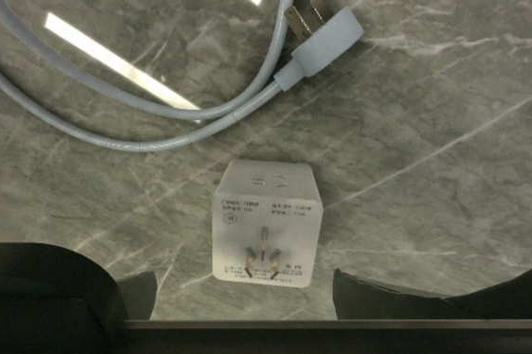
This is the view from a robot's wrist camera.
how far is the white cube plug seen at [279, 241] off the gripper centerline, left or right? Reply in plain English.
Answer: 1.9 cm to the right, more or less.
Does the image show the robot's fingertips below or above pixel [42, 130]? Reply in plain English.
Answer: In the image, the robot's fingertips are below pixel [42, 130].
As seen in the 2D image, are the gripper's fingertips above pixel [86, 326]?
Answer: Yes.
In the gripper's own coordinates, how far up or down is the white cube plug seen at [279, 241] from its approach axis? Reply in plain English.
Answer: The up/down offset of the white cube plug seen at [279, 241] from the tool axis, in the gripper's frame, is 1.4 cm down.
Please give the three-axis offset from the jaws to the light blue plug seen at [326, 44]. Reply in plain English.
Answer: 4.0 cm to the right, 8.3 cm up and 6.4 cm forward from the fingertips.
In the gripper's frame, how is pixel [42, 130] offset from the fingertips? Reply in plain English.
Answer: Measured from the fingertips in the tool frame, pixel [42, 130] lies 14.8 cm to the left, 2.2 cm up and 10.7 cm forward.
